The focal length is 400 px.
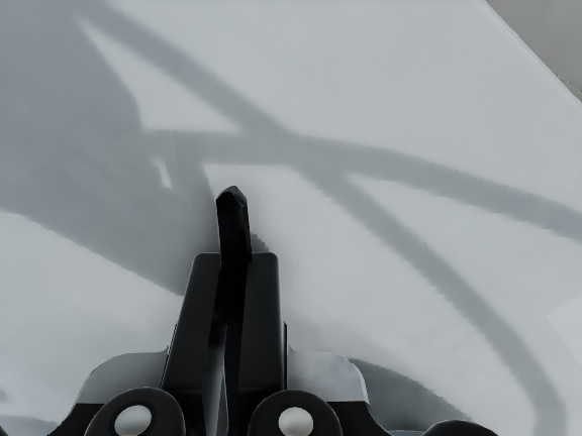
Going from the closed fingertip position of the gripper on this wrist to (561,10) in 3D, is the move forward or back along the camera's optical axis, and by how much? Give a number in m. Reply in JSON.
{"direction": "forward", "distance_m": 0.100}

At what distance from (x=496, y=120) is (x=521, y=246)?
28 mm

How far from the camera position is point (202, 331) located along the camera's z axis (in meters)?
0.066

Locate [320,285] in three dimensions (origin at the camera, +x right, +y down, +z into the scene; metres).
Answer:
(0.007, 0.016, 0.095)

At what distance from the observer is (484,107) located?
0.241 ft

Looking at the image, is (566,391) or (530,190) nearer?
(530,190)

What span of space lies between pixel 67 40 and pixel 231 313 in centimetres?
6.7

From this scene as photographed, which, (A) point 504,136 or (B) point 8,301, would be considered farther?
(B) point 8,301

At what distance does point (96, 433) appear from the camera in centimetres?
4.7

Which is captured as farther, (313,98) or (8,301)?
(8,301)

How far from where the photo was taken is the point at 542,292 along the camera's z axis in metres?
0.090

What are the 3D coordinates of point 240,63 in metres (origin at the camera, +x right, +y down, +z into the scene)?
(-0.009, -0.029, 0.073)

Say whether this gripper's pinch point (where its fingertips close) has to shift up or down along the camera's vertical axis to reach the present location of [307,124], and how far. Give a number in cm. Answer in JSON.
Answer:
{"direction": "up", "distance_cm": 3.4}

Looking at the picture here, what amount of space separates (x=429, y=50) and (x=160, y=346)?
9.7cm

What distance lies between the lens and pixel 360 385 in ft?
0.200

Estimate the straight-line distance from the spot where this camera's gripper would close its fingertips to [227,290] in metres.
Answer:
0.004

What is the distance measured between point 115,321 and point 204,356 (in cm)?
5.8

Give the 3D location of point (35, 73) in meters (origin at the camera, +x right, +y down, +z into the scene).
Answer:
(-0.051, -0.029, 0.077)

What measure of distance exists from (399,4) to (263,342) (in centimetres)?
6.0

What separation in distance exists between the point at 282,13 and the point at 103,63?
3.6 centimetres

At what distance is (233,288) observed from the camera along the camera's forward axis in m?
0.090

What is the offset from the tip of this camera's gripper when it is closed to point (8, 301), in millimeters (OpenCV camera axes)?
(-67, 7, 13)

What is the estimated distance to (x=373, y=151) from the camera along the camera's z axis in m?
0.079

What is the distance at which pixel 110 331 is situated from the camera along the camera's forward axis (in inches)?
4.29

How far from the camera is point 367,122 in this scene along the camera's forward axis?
0.076m
